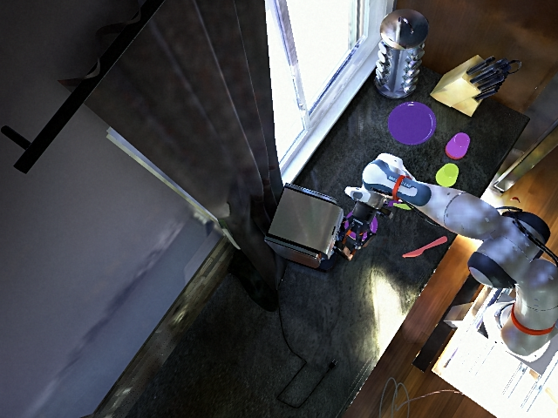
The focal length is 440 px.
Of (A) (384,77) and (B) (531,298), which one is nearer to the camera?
(B) (531,298)

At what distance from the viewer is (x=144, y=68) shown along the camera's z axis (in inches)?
26.73

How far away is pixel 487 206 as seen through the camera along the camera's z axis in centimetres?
109.4

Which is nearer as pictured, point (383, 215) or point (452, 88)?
point (383, 215)

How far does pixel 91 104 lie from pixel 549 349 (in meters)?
1.654

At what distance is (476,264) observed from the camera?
1086 millimetres

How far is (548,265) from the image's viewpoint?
1.073m

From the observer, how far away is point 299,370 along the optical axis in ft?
5.242

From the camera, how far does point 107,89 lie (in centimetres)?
61.0

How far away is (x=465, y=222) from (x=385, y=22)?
0.816 meters

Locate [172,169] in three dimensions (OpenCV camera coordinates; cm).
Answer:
(-21.6, -8.0, 89.7)

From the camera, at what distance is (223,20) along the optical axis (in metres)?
0.773

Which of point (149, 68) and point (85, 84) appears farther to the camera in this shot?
point (149, 68)

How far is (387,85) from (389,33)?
0.310 meters

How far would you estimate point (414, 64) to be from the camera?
5.162ft

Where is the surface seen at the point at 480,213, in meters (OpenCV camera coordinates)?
(0.494, 0.012, 1.084)

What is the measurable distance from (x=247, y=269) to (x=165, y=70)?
3.624 ft
